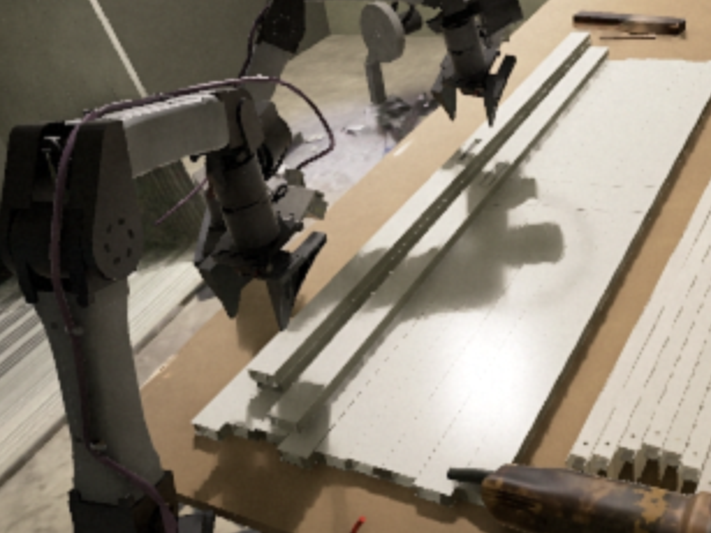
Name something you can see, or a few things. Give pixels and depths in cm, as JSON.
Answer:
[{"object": "white slat", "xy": [462, 448], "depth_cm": 86.8}]

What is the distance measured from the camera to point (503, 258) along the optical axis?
115.8cm

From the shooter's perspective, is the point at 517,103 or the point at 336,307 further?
the point at 517,103

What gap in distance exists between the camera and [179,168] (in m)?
2.89

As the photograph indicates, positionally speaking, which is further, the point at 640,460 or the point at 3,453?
the point at 3,453

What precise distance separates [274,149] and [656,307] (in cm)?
49.8

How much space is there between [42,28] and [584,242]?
2294mm

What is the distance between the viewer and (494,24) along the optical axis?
1250mm

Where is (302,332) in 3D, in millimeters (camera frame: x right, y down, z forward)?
(-67, 84, 1034)

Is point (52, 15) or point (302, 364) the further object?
point (52, 15)

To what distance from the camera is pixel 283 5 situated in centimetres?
119.8

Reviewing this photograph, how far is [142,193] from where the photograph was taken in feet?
10.01

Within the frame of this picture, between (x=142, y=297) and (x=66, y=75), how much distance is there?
2.695 feet

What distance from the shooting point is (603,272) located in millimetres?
1086

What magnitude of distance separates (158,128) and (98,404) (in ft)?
0.80

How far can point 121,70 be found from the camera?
275.3 cm

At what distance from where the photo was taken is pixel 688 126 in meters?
1.40

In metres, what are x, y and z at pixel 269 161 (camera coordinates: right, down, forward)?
(-0.098, -0.121, 0.933)
